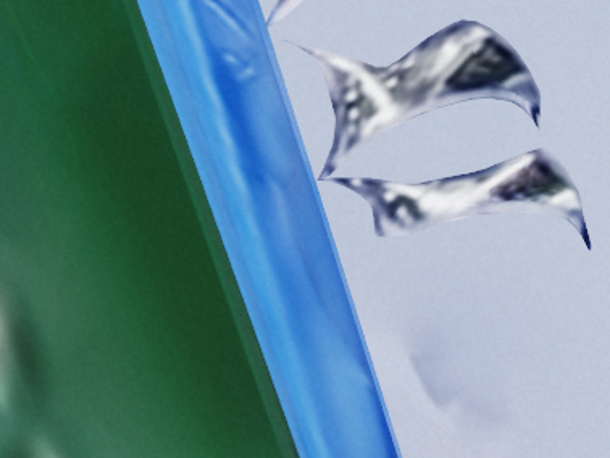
Operator: What is the distance between the camera and the spot at x=428, y=16? Measure in centimeters. Roughly is fine.
Robot: 41 centimeters
Operator: What's the camera depth reading for the spot at x=362, y=365? Measure in centimeters. Roughly is fine.
Robot: 51 centimeters
Operator: Give me the range from the camera to the spot at x=599, y=402. Measure in centimeters. Roughly is fine.
Robot: 47 centimeters
Operator: Give me the depth of the spot at x=552, y=350. Measure in centimeters. Roughly is fine.
Robot: 47 centimeters
Operator: In the actual world, the spot at x=599, y=402 is how far from the spot at x=334, y=392? Measure in centimeters. Roughly is fine.
Robot: 13 centimeters
Operator: At what distance from the camera does the spot at x=478, y=133 appear? Measure in centimeters. Roughly is fine.
Robot: 43 centimeters
Operator: Quick one: depth of the spot at x=420, y=312? Measure in centimeters. Roughly is fine.
Robot: 49 centimeters
